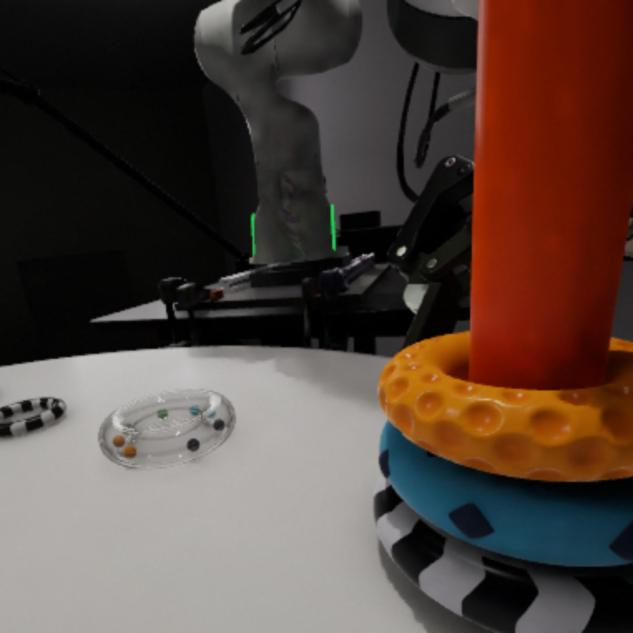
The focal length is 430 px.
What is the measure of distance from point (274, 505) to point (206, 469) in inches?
2.16

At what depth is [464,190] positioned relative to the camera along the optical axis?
0.21m

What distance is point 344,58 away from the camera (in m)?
0.72

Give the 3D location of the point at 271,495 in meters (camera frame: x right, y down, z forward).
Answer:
(-0.023, 0.090, 0.194)

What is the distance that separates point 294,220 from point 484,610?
2.135 ft

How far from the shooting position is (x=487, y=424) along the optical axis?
10.8cm

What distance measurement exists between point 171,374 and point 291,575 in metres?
0.29

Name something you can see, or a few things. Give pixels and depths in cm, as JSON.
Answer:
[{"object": "yellow orange ring", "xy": [444, 414], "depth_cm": 11.4}, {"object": "transparent ring", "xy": [140, 417], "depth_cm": 26.2}]

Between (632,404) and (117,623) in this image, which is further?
(117,623)

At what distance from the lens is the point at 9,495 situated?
205 mm

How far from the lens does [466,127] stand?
1759mm

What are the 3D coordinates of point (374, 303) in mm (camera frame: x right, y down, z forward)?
(75, -5, 620)

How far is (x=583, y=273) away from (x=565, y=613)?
0.09 meters

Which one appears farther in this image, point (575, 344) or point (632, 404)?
point (575, 344)

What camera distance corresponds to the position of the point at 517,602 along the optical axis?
0.357ft

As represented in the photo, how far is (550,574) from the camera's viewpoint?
0.11m

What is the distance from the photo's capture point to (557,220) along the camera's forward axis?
0.394 ft
